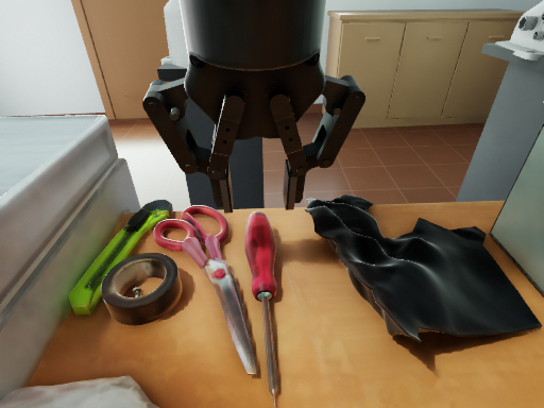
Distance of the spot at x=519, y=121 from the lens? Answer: around 59.2 centimetres
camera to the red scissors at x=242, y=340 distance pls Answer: around 22.8 centimetres
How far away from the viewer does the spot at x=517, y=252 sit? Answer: around 29.4 centimetres
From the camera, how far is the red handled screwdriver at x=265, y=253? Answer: around 27.9 centimetres
